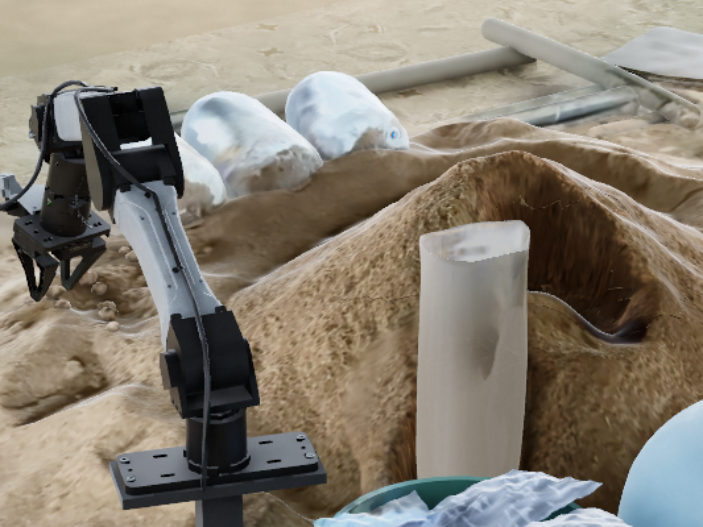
(1) Who is nearer to the camera, the brown mound at (511,174) or the spot at (685,490)?
[A] the brown mound at (511,174) [B] the spot at (685,490)
Solution: B
(2) Who is nearer to the camera, the spot at (94,273) or the spot at (559,439)?
[A] the spot at (94,273) [B] the spot at (559,439)
Solution: B
(3) How far does the camera sit from the spot at (300,169)?
[A] 3.54 m [B] 5.03 m [C] 1.74 m [D] 2.48 m
Solution: A
(4) How far into the scene is the spot at (592,366), counting from the camera?
[A] 1.60 m [B] 2.97 m
Solution: B
(5) Please determine how far apart the brown mound at (511,174) and the spot at (559,439) are.
[A] 0.09 m [B] 0.40 m [C] 0.19 m
Solution: B
